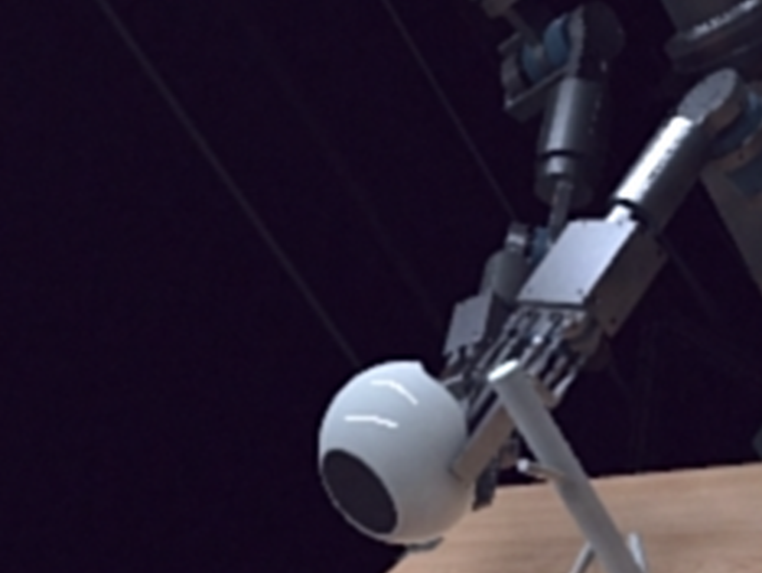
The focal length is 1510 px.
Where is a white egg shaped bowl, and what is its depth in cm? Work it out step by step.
Pixel: (379, 444)
Opposite edges: (383, 364), (405, 543)
Span in pixels = sqrt((405 - 383)**2 + (543 - 364)**2) = 180 px
Real span ~ 13.2 cm
Depth = focal length * real span / span in pixels = 1510 * 13.2 / 180 = 110.7 cm
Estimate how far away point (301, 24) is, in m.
2.494
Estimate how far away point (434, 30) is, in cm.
267.5
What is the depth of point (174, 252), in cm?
236.7
